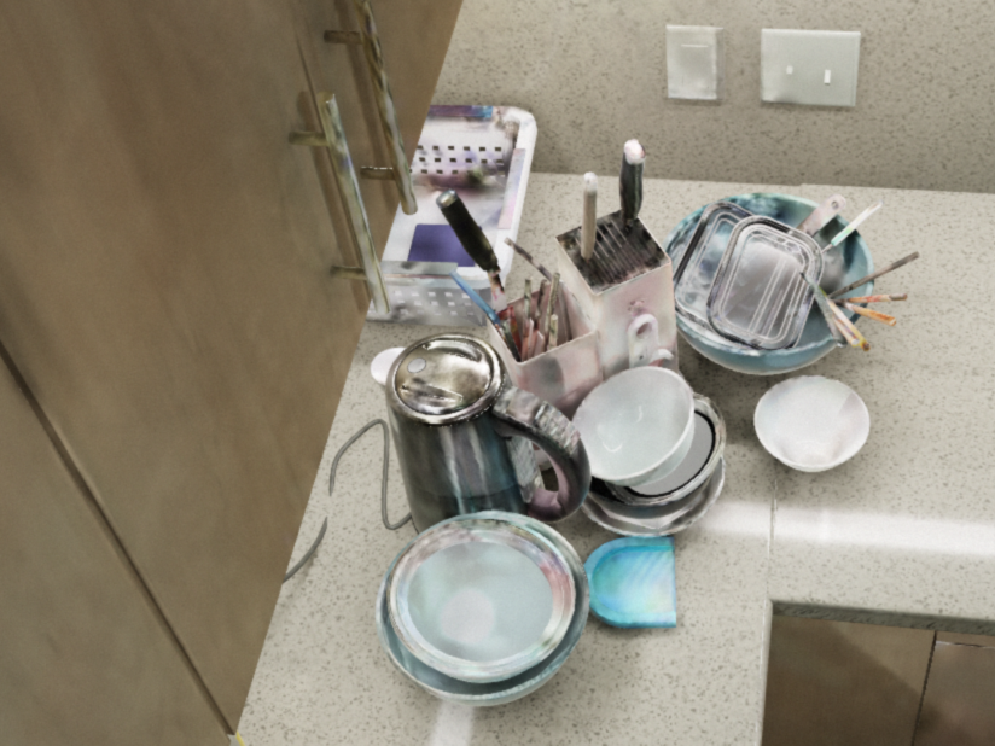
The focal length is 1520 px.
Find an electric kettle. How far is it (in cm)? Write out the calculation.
Position in the image: (472, 421)
Endpoints: (397, 456), (559, 410)
Apparent size = sqrt((559 - 397)^2 + (456 - 410)^2) = 168 px
True size ≈ 18.0 cm
Depth = focal length * true size / apparent size = 1520 * 18.0 / 168 = 162.9 cm
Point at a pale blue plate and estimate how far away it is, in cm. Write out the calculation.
Position in the image: (471, 608)
Endpoints: (386, 599), (573, 599)
Apparent size = 573 - 386 = 187 px
True size ≈ 19.0 cm
Depth = focal length * true size / apparent size = 1520 * 19.0 / 187 = 154.4 cm
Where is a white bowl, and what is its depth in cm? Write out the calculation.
Position in the image: (808, 436)
Endpoints: (755, 423), (869, 423)
Apparent size = 869 - 755 = 114 px
True size ≈ 12.7 cm
Depth = focal length * true size / apparent size = 1520 * 12.7 / 114 = 169.3 cm
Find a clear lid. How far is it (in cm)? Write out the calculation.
Position in the image: (767, 286)
Endpoints: (717, 268), (812, 304)
Apparent size = sqrt((812 - 717)^2 + (304 - 268)^2) = 102 px
True size ≈ 11.9 cm
Depth = focal length * true size / apparent size = 1520 * 11.9 / 102 = 177.3 cm
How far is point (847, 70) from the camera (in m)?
1.857
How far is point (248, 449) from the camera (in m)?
0.937
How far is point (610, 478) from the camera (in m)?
1.637
